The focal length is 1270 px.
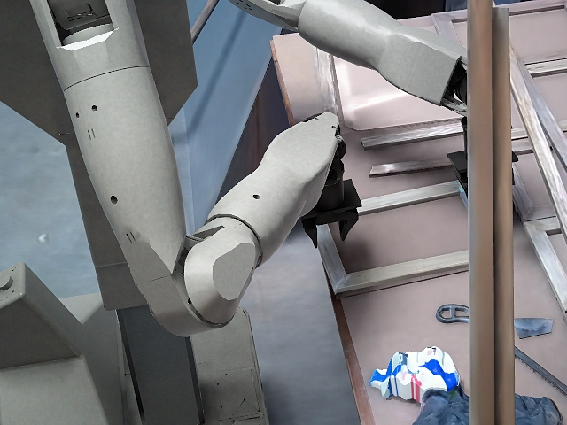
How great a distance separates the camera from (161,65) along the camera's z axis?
6.178ft

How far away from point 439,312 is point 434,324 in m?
0.023

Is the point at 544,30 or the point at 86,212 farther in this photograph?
the point at 544,30

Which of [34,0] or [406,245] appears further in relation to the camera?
[406,245]

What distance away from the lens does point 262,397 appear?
2553 millimetres

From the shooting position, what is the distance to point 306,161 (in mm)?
1849

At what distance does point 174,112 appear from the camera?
76.62 inches

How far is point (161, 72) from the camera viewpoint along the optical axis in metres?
1.892

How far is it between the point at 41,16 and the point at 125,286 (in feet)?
2.383

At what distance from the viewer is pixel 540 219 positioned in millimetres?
2162

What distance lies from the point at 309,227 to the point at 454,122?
469mm

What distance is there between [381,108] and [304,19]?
1.221 ft

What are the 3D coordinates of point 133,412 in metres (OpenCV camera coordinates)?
(-0.301, 0.401, 2.552)

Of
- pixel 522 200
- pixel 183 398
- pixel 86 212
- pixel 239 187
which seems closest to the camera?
pixel 239 187

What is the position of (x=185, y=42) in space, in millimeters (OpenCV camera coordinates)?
(-143, -250, 1862)

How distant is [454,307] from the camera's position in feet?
6.675

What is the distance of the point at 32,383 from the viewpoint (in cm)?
234.3
